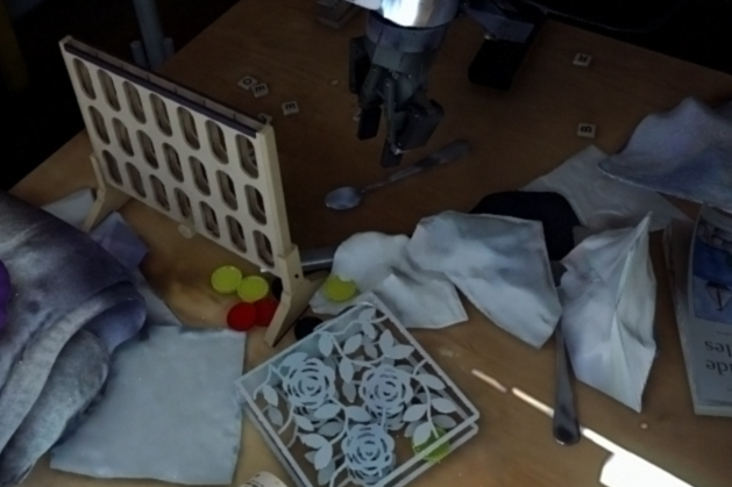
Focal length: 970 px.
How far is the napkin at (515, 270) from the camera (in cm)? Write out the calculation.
Actual span ≈ 14.2 cm
Edges: (439, 213), (560, 303)
Apparent span = √((560 - 439)² + (303 - 213)²) = 151 px
Distance = focal length × actual span / apparent span = 970 × 14.2 / 151 = 91.2 cm
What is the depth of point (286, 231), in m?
0.902
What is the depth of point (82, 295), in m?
0.913
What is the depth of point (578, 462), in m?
0.820
